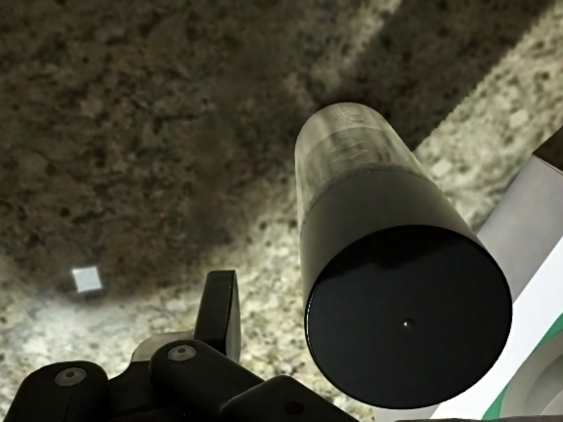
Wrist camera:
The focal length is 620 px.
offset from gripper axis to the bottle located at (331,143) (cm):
1.2 to the left, 2.1 up
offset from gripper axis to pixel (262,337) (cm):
4.2 to the left, 10.7 down
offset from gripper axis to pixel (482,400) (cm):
6.0 to the right, 10.1 down
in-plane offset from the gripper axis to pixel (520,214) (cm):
8.3 to the right, 2.5 down
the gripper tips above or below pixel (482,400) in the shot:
above
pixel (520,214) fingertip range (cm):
15.1
